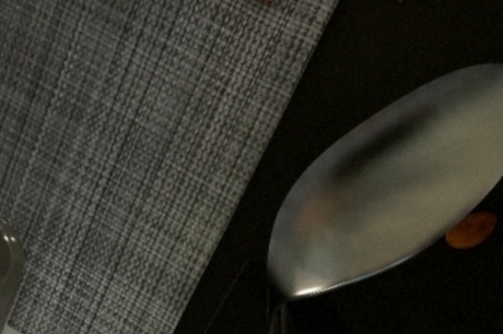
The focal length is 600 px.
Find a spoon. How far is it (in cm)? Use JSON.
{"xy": [402, 176], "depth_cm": 8.7}
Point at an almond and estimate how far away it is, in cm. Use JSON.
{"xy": [482, 226], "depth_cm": 21.9}
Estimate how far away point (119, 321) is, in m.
0.272
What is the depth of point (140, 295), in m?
0.267
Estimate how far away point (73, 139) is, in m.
0.261
